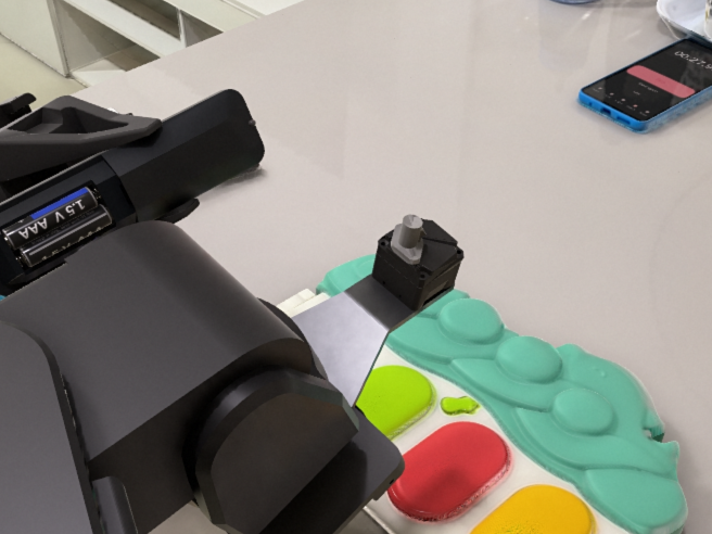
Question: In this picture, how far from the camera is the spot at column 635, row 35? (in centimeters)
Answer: 98.3cm.

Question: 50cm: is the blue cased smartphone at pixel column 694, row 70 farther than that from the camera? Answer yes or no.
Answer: Yes.

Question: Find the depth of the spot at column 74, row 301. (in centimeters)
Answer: 25.0cm.

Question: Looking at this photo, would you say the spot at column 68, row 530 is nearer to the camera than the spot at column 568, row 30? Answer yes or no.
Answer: Yes.

